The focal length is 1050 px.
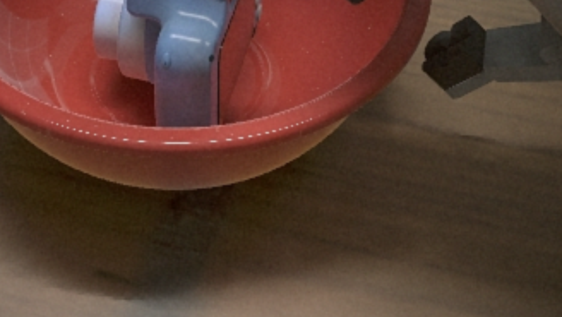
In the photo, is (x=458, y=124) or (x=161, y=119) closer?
(x=161, y=119)

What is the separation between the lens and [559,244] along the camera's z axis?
1.111 feet

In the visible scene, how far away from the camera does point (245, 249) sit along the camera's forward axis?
0.328 meters

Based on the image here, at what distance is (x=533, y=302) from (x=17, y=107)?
0.539 feet

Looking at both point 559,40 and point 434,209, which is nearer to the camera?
point 559,40

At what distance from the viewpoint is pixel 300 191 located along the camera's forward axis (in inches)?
13.58

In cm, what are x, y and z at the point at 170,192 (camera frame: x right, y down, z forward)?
(-3.6, 1.1, 34.0)

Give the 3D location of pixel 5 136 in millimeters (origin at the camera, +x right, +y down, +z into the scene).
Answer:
(-93, -8, 351)

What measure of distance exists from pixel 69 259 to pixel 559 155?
6.66 inches

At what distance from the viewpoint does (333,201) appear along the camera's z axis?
343 mm

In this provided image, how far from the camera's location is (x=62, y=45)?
376 mm

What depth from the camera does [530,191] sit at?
1.156ft

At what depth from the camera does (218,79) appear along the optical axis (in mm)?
325

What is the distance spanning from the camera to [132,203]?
336 millimetres

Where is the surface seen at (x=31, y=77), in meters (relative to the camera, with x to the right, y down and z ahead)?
(-0.086, -0.028, 0.360)

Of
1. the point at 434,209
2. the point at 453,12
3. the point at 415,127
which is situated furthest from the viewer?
the point at 453,12

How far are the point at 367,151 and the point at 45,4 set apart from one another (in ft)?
0.422

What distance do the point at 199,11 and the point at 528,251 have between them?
12.8 cm

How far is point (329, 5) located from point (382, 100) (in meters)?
0.040

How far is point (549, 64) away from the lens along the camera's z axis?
0.320 metres

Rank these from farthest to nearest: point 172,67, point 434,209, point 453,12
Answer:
point 453,12, point 434,209, point 172,67

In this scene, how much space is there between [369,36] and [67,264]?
4.99 inches

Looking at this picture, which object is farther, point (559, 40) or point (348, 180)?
point (348, 180)
